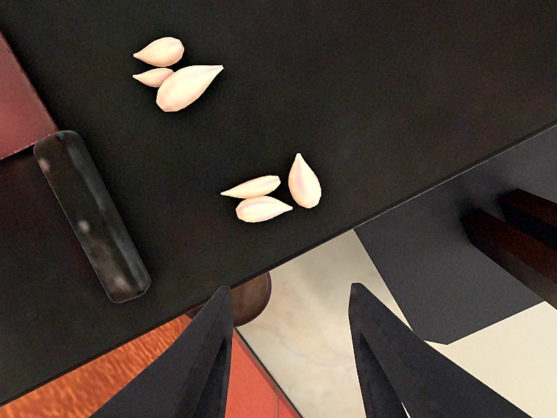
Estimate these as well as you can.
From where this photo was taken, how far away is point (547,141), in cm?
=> Around 72.4 centimetres.
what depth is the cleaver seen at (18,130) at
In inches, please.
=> It's roughly 7.5 inches from the lens.
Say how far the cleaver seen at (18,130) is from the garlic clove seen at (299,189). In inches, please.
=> roughly 6.7 inches
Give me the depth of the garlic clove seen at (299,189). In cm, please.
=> Looks like 19.5 centimetres.
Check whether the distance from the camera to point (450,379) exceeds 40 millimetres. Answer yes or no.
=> Yes
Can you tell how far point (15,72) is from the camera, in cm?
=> About 18.1 centimetres.
